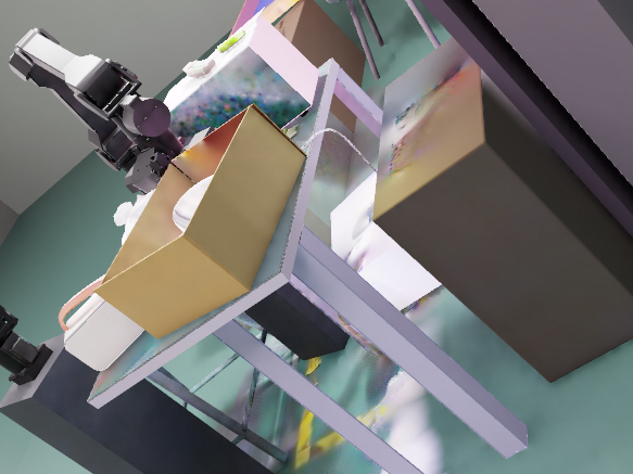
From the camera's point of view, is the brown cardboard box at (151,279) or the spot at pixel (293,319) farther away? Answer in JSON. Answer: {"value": "spot at pixel (293,319)"}
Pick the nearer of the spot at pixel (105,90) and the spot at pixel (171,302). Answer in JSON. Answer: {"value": "spot at pixel (171,302)"}
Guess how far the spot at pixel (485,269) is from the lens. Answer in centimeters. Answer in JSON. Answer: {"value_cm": 138}
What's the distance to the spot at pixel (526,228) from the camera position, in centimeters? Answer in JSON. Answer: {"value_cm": 132}
